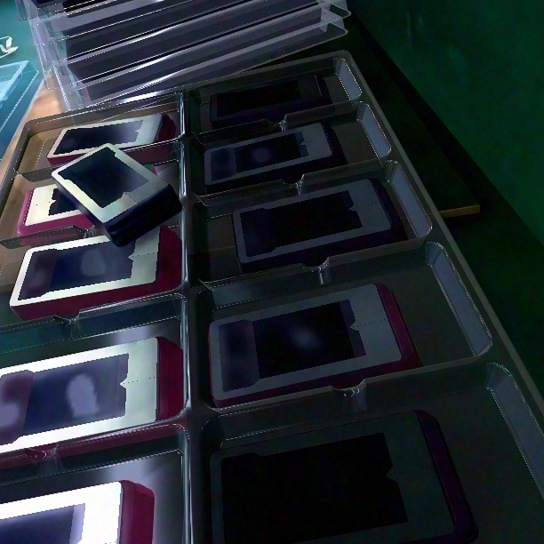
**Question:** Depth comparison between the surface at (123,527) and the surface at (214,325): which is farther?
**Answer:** the surface at (214,325)

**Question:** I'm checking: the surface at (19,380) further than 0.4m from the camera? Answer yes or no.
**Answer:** no

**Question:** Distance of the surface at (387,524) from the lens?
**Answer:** 0.208m

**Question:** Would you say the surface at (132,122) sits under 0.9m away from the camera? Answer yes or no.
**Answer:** yes

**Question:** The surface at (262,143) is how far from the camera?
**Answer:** 0.409m

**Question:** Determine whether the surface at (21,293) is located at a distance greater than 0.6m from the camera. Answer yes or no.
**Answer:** no

